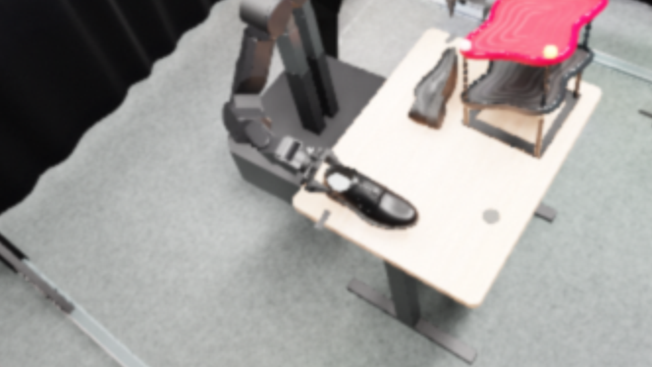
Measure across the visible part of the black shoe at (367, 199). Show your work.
True size ≈ 28.8 cm
Edges: (324, 173), (414, 227)
Apparent size = sqrt((414 - 324)^2 + (227 - 173)^2) = 105 px
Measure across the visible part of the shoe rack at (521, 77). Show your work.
True size ≈ 31.9 cm
Edges: (467, 36), (581, 74)
Apparent size = sqrt((581 - 467)^2 + (74 - 36)^2) = 120 px
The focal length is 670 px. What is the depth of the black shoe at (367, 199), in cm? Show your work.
Depth = focal length * true size / apparent size = 670 * 28.8 / 105 = 183.8 cm
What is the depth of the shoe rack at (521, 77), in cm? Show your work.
Depth = focal length * true size / apparent size = 670 * 31.9 / 120 = 178.1 cm
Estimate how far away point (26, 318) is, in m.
2.628
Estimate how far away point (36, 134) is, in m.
2.865
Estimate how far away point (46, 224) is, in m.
2.895
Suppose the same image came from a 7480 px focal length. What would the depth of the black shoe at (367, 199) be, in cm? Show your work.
Depth = focal length * true size / apparent size = 7480 * 28.8 / 105 = 2051.7 cm
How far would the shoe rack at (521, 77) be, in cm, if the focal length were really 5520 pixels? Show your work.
Depth = focal length * true size / apparent size = 5520 * 31.9 / 120 = 1467.4 cm
